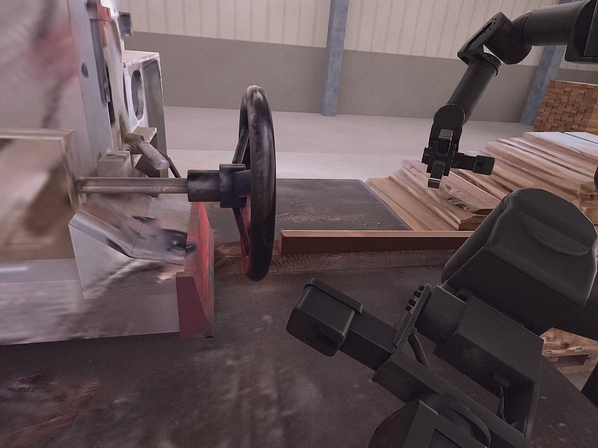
point (456,142) behind the black handwheel seen at (255,147) (depth):
63.7 cm
larger camera distance the long wooden strip seen at (313,245) or the stacked wooden plank seen at (575,144):
the stacked wooden plank
point (269,417) distance from viewpoint:
38.4 cm
sensor-to-point (592,276) distance:
26.9 cm
